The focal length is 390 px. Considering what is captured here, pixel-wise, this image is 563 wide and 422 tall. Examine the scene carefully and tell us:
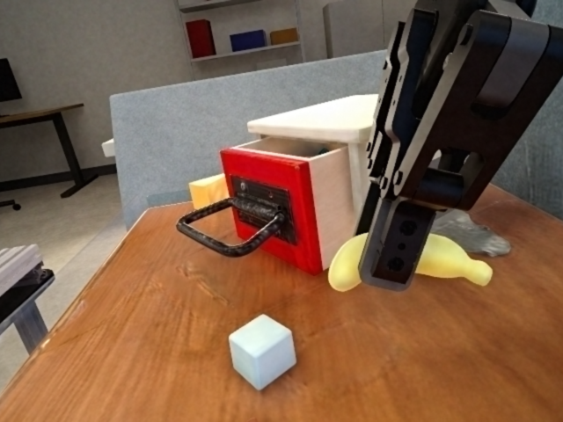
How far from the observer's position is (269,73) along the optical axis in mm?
581

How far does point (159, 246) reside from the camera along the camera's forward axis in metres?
0.379

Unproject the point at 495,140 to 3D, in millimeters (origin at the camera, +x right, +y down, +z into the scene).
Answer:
(61, -20, 111)

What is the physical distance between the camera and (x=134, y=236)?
41.3cm

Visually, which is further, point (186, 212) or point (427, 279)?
point (186, 212)

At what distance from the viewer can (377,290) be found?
257 mm

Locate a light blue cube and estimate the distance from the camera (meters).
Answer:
(252, 357), 0.186 meters

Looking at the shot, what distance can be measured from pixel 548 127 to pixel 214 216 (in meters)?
0.327

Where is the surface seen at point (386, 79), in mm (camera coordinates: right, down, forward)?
(47, -59, 174)

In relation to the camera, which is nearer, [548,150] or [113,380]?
[113,380]

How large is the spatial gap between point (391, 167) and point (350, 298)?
0.426ft

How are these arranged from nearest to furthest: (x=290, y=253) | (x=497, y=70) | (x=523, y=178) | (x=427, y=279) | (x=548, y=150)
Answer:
(x=497, y=70)
(x=427, y=279)
(x=290, y=253)
(x=548, y=150)
(x=523, y=178)

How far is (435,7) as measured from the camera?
0.462 feet

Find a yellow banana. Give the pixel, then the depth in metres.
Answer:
(446, 252), 0.168 metres

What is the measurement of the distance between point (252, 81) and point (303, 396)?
49.0 cm

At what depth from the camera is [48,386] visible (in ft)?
0.715

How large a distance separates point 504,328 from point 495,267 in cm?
6.4

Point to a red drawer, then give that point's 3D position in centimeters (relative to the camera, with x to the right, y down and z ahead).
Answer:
(301,208), at (1.4, -0.2, 26.8)

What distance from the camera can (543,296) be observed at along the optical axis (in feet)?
0.748

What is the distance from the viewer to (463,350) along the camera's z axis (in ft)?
0.652
